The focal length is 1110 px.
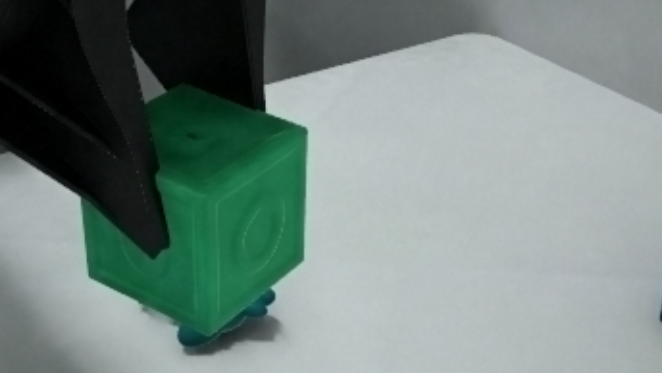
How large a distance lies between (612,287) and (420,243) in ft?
0.385

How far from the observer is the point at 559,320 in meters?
0.622

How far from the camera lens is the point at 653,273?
2.179 feet

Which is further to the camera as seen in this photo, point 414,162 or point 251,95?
point 414,162

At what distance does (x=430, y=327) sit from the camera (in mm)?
614

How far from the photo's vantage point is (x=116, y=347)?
59.5 cm

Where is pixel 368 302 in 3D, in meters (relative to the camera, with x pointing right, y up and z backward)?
(0.021, -0.066, -0.634)

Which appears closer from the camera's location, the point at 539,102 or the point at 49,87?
the point at 49,87

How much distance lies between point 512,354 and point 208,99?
0.937 ft

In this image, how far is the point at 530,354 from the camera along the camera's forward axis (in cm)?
59.5

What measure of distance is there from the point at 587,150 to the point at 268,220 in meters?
0.488

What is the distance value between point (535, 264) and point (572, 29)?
1.013ft

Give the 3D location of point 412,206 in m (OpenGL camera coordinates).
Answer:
(0.053, -0.013, -0.730)

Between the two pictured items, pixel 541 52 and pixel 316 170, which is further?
pixel 541 52

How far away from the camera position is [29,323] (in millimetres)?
612

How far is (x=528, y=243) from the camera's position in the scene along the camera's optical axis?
692 mm

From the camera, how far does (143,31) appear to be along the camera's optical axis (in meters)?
0.387
